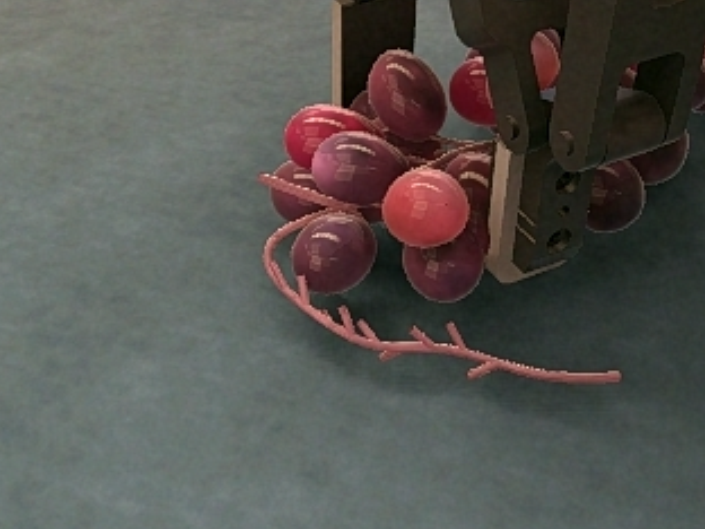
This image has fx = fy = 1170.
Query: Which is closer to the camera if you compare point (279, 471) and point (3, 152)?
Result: point (279, 471)
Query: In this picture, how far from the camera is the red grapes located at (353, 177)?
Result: 27.8 cm
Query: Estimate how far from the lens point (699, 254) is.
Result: 31.2 cm
